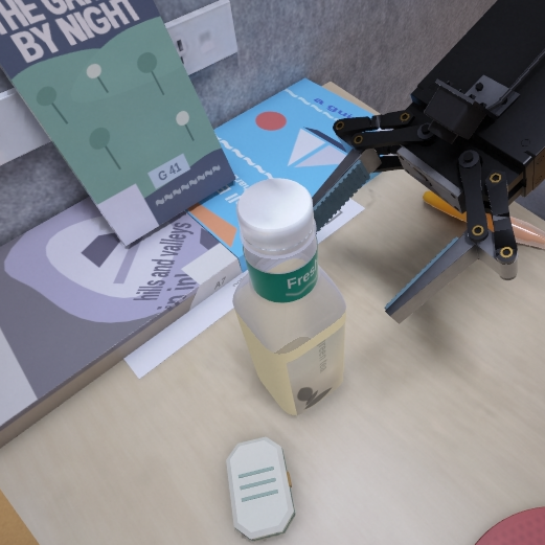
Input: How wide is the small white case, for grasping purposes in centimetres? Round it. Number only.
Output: 4
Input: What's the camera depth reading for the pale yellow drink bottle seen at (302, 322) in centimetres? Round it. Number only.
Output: 25
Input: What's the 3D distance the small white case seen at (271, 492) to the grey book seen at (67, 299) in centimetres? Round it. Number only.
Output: 26
